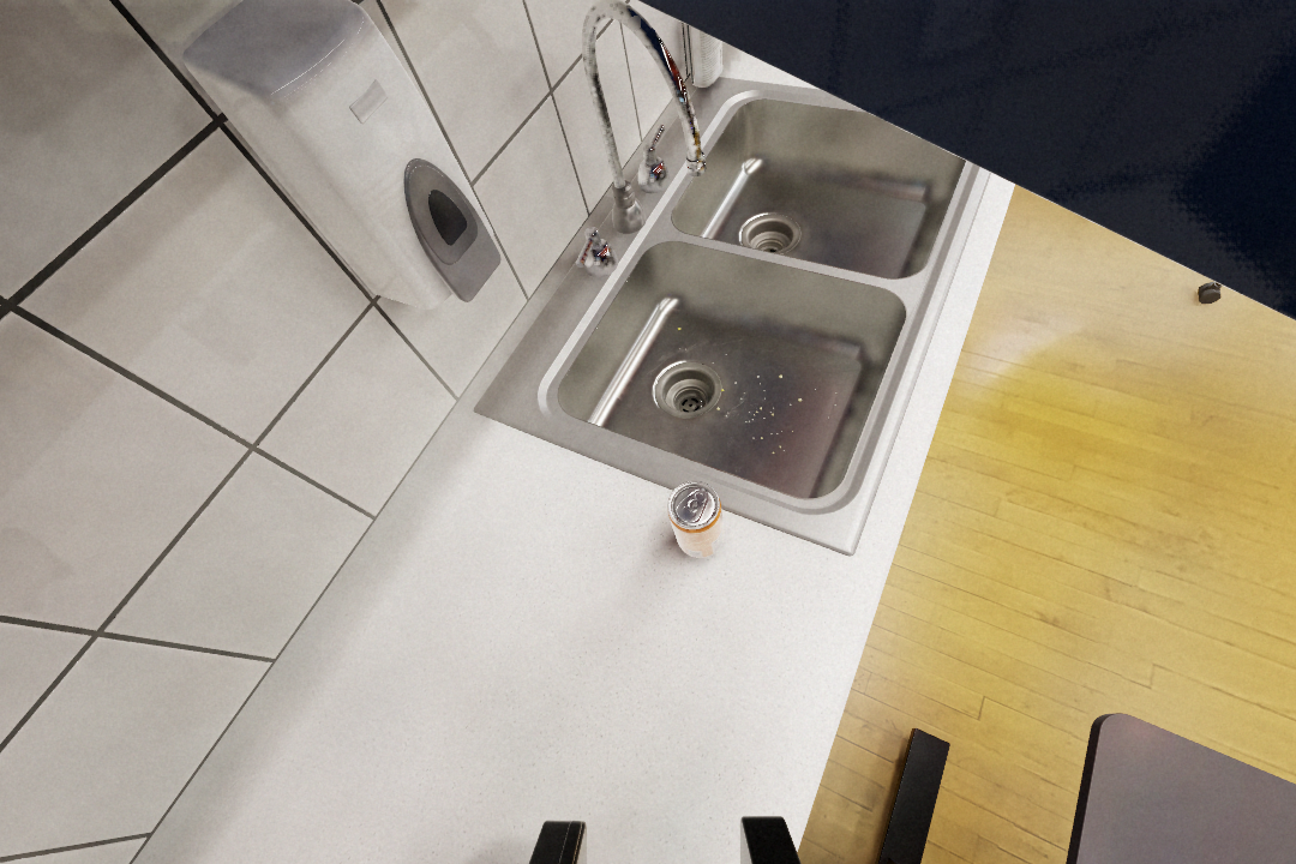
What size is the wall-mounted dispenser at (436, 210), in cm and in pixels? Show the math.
True size ≈ 13.6 cm
Opposite edges: (408, 164), (483, 285)
Apparent size = √((483 − 408)² + (285 − 164)²) = 142 px
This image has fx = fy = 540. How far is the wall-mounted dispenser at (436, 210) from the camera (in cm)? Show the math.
Distance = focal length × true size / apparent size = 540 × 13.6 / 142 = 51.7 cm
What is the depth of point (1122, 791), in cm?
45.3
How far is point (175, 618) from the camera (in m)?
0.534
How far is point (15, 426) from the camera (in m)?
0.387
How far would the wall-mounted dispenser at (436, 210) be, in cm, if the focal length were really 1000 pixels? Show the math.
Distance = focal length × true size / apparent size = 1000 × 13.6 / 142 = 95.8 cm
